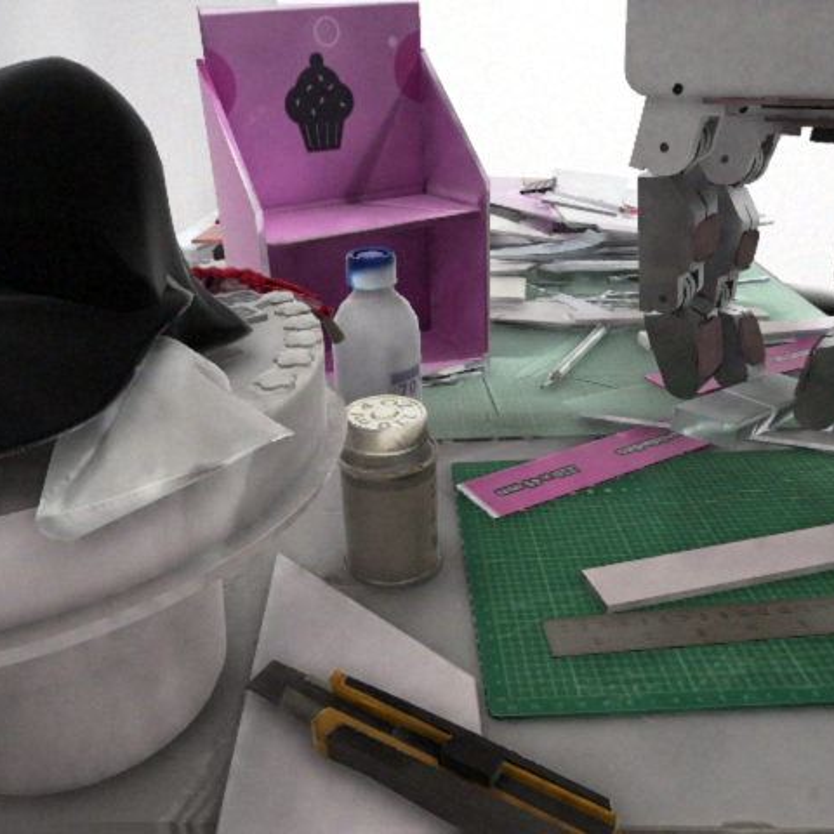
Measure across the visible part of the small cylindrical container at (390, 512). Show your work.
Real size ~ 5.1 cm
Endpoints: (342, 516), (437, 510)
Apparent size = sqrt((437 - 342)**2 + (516 - 510)**2) = 95 px
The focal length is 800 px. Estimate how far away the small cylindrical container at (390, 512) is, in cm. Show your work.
Distance from the camera = focal length * real size / apparent size = 800 * 5.1 / 95 = 42.9 cm
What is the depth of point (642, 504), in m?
0.490
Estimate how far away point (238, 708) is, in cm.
35.7
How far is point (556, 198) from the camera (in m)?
1.081
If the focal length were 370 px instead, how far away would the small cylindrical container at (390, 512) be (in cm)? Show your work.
Distance from the camera = focal length * real size / apparent size = 370 * 5.1 / 95 = 19.9 cm
